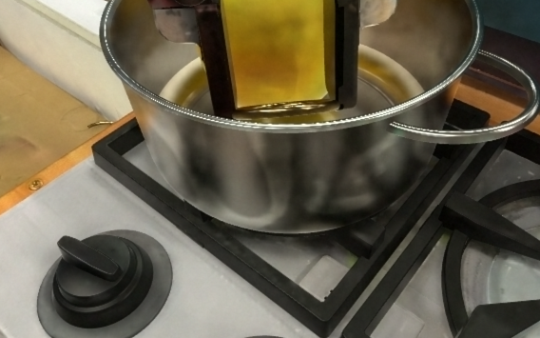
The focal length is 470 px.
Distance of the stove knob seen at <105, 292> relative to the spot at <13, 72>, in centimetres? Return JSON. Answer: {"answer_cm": 39.6}
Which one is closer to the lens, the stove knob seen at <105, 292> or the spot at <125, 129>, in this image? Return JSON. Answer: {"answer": "stove knob seen at <105, 292>"}
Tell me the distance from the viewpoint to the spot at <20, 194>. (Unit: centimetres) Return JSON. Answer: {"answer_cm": 23.5}
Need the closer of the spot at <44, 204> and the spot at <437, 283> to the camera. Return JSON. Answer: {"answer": "spot at <437, 283>"}
